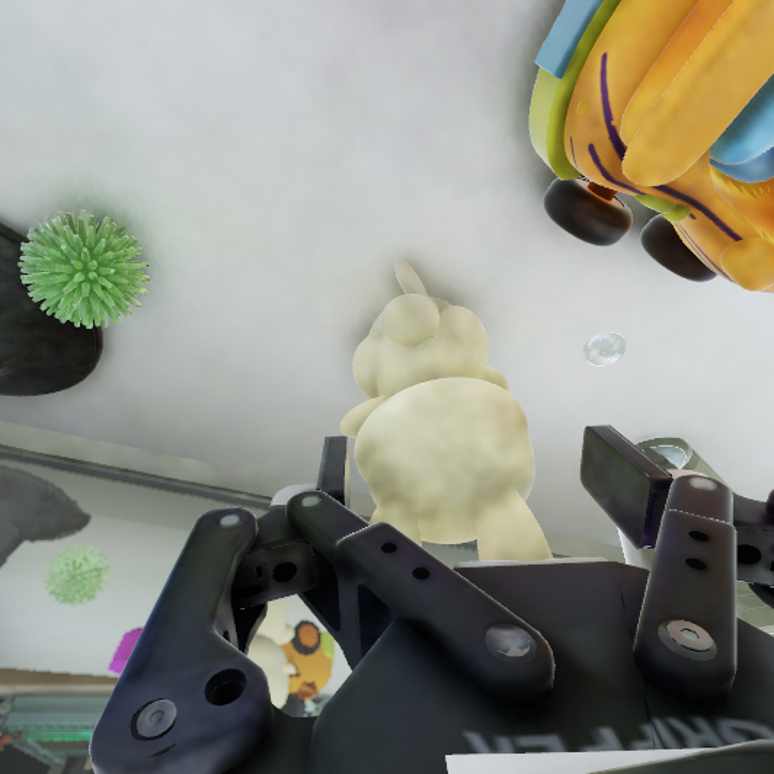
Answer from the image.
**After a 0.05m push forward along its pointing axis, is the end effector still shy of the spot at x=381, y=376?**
No.

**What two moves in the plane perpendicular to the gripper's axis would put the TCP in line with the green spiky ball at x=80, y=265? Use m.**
0.124 to the left; 0.060 up

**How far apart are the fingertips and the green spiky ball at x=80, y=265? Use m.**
0.138

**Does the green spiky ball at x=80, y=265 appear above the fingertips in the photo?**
Yes.

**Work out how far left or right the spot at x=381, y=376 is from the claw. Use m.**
0.026 to the left

